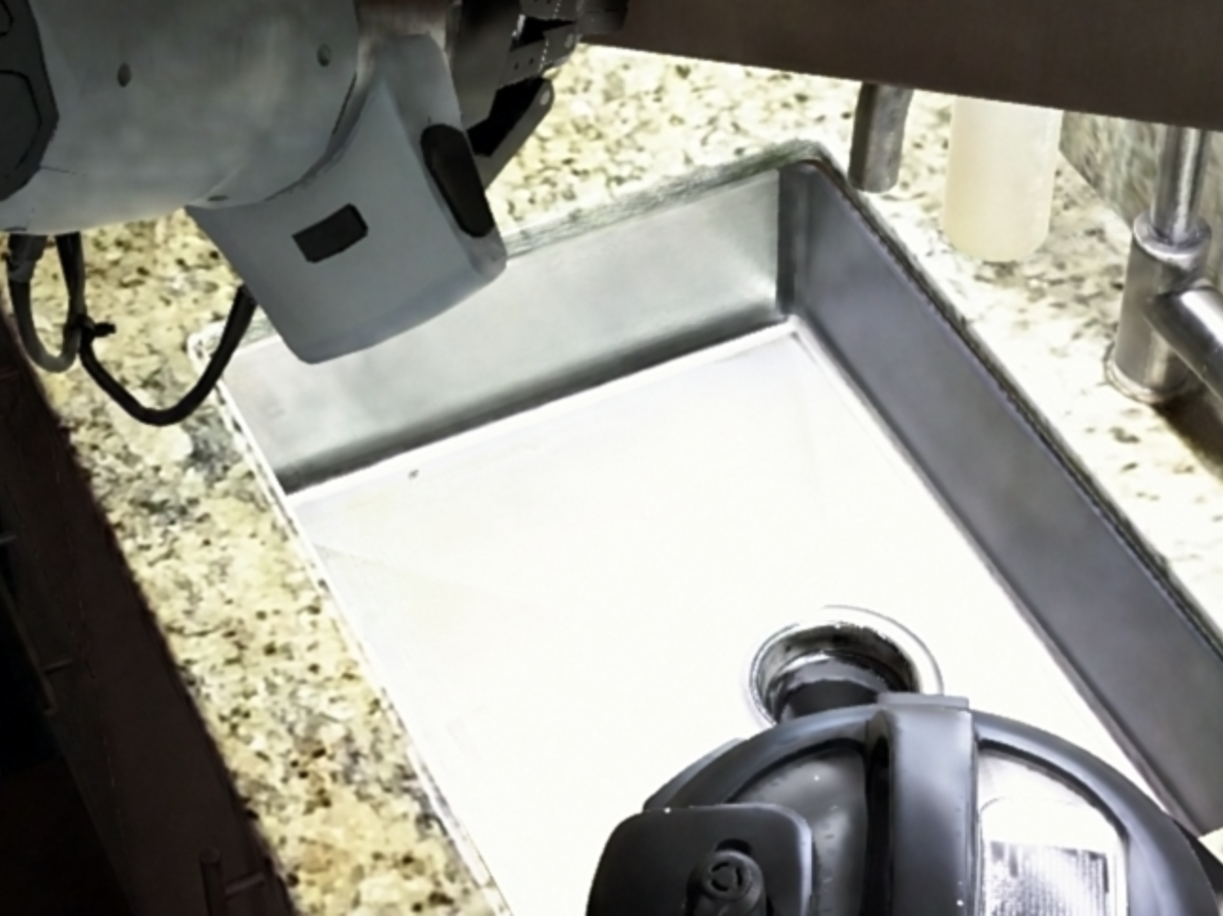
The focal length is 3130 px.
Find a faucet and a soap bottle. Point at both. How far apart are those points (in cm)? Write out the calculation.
Faucet: pixel (1167, 344), depth ≈ 166.7 cm
Soap bottle: pixel (1013, 169), depth ≈ 172.3 cm
Offset across the image ≈ 11.7 cm
Depth offset = 172.3 - 166.7 = 5.6 cm
Total distance = √(offset across the image² + depth offset²) = √(11.7² + 5.6²) = 13.0 cm
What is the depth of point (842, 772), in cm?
123.2
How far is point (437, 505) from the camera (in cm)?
186.7
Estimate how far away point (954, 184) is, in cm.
175.5
